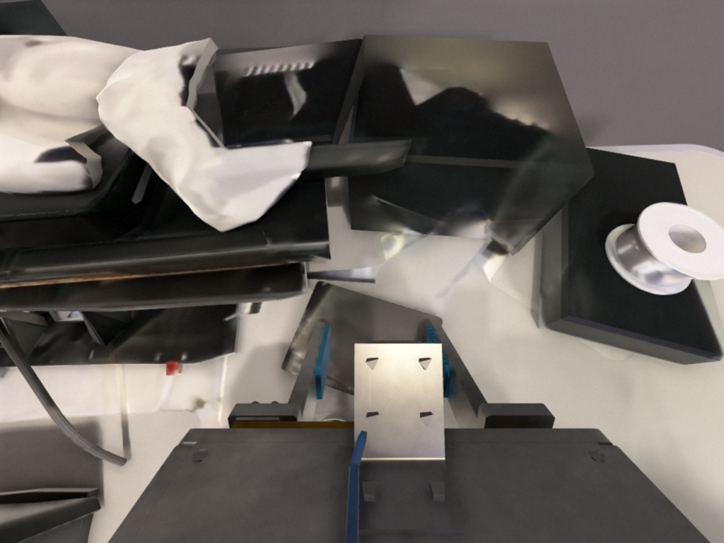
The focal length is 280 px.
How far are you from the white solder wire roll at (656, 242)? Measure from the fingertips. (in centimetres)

18.9 centimetres.

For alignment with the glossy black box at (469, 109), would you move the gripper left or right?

Right.

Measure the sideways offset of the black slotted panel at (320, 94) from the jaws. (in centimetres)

Left: 3.7 centimetres.

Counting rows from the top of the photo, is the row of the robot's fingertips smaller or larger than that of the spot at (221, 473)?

Smaller.

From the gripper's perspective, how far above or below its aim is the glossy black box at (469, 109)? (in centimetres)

Up: 14.9 centimetres.

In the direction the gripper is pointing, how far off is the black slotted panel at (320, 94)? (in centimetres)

3.1 centimetres.

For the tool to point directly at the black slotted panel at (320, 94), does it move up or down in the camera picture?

Up.

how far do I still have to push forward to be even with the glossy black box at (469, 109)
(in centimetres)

4.7 centimetres.

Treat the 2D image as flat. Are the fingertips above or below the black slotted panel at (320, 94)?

Below.

